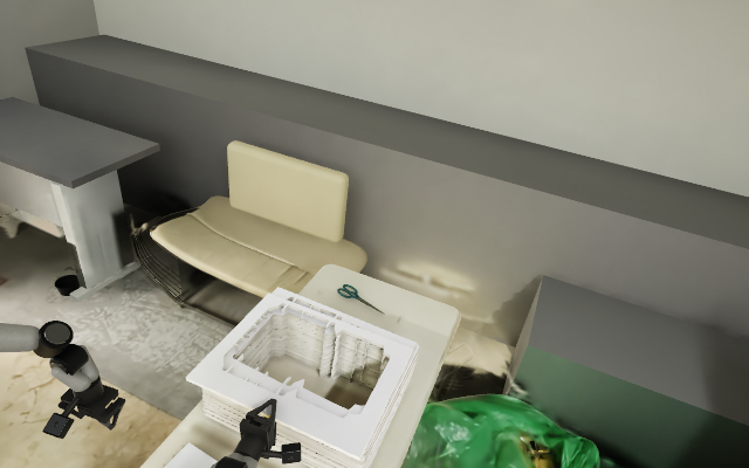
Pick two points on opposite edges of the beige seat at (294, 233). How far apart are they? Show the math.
Actual span ≈ 98.3 cm
Endpoints: (201, 205), (367, 255)
Apparent span = √((367 - 201)² + (255 - 205)²) = 173 px
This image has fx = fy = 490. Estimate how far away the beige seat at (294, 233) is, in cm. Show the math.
Distance = focal length × actual span / apparent span = 490 × 98.3 / 173 = 278.4 cm
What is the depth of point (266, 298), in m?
1.454
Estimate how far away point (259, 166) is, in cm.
253.5
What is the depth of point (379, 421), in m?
1.169
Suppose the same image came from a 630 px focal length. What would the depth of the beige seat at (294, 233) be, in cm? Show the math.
Distance = focal length × actual span / apparent span = 630 × 98.3 / 173 = 358.0 cm
